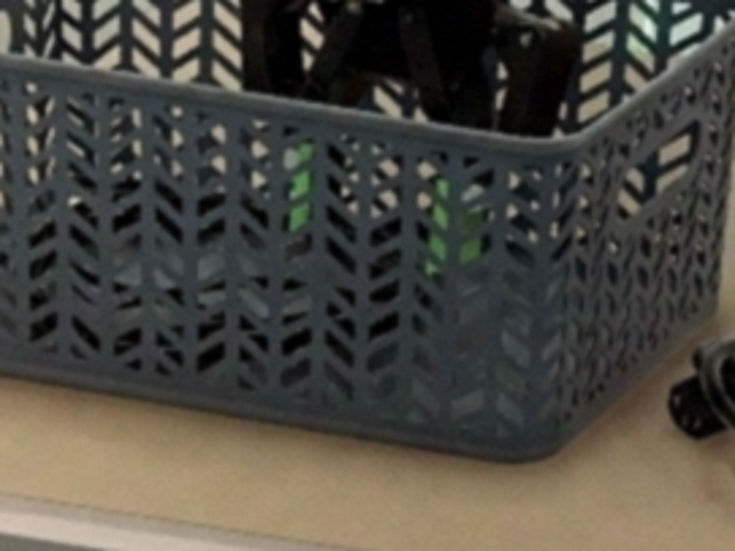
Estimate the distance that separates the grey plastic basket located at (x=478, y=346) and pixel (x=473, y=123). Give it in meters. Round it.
As the crow flies, the grey plastic basket located at (x=478, y=346) to pixel (x=473, y=123) is 0.1 m.

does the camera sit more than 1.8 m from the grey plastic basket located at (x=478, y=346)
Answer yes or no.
Yes.

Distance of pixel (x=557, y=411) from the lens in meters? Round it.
From the lens, pixel (x=557, y=411) is about 2.3 m away.

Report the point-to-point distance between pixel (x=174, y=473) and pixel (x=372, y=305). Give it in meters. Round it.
The distance of pixel (x=174, y=473) from pixel (x=372, y=305) is about 0.2 m.

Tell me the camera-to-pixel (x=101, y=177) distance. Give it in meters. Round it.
The estimated depth of pixel (x=101, y=177) from the camera is 2.3 m.

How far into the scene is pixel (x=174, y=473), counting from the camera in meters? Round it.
The estimated depth of pixel (x=174, y=473) from the camera is 2.3 m.

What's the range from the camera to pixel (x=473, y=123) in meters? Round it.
Pixel (x=473, y=123) sits 2.4 m from the camera.

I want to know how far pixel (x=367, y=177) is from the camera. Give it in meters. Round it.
The distance between the lens and pixel (x=367, y=177) is 2.3 m.

